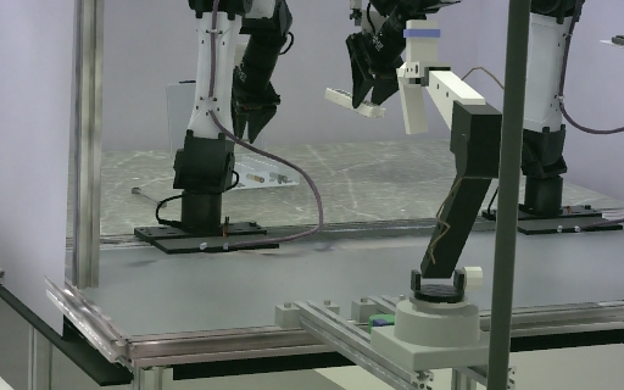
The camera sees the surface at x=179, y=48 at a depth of 3.8 m.
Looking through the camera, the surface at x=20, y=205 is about 2.9 m away.
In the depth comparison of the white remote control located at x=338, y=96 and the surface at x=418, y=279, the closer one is the surface at x=418, y=279.
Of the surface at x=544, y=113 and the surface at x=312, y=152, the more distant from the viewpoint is the surface at x=312, y=152.
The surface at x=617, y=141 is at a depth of 3.7 m.
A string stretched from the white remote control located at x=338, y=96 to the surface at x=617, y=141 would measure 0.5 m.
